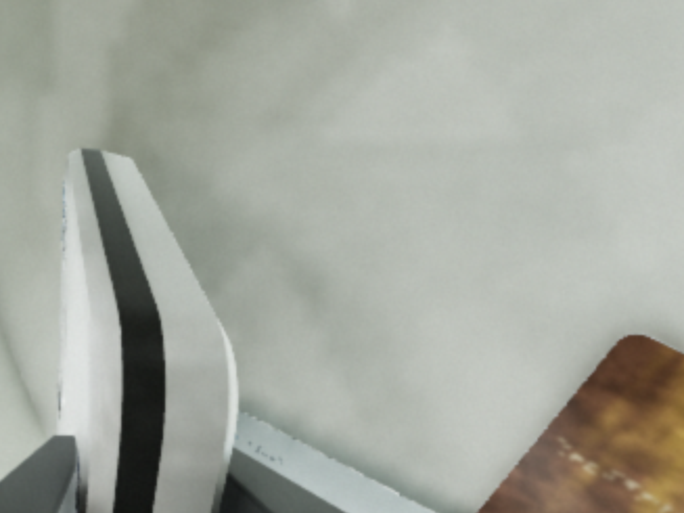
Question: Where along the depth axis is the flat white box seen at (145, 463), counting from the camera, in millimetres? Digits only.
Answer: 72

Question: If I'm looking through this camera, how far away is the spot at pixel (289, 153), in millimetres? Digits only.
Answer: 170

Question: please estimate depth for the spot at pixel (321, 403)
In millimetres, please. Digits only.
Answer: 171

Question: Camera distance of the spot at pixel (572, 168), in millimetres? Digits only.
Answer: 145

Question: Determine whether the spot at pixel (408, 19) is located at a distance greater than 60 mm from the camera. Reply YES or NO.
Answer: YES

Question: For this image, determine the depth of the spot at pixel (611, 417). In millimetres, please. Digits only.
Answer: 142

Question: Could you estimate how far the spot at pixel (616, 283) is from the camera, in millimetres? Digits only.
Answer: 143

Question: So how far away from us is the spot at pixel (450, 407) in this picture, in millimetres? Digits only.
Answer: 157

